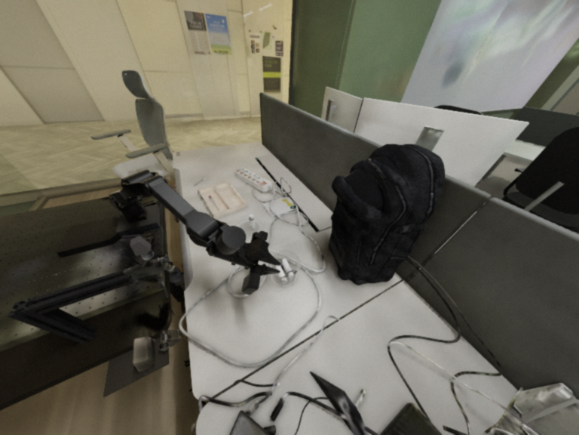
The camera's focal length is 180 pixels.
As the crow flies, the black backpack seen at (373,186) to the wooden tray seen at (231,199) is 768 millimetres.
Measured from the camera, the light grey cable seen at (268,359) is 483 millimetres away.
Measured from the camera, pixel (287,174) is 1271 millimetres away.
Along the camera's viewing axis, the wooden tray seen at (231,199) is 1013 millimetres out.
The nearer to the camera, of the black backpack seen at (373,186) and the chair seen at (161,156), is the black backpack.
